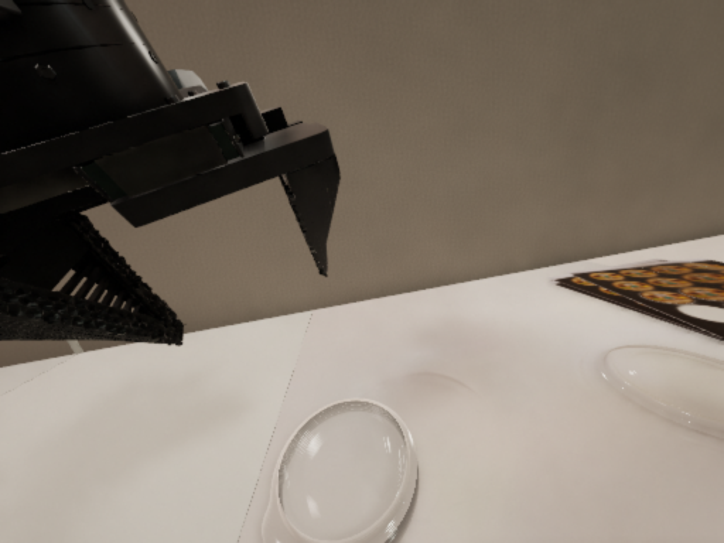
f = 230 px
Q: How far off is the sticker sheet at 672,272 from whoever took this picture? In metres, please.
A: 0.529 meters.
Q: Could you estimate how far the spot at 480,153 is from the camera? In metres, please.
A: 0.596 meters.
Q: The black sticker sheets at 566,279: how much farther than the clear plastic container lid at 699,388? In metres, please.
A: 0.327 meters.
Q: For the log: distance between the clear plastic container lid at 699,388 and the sticker sheet at 672,272? In metres, please.
A: 0.453 meters.
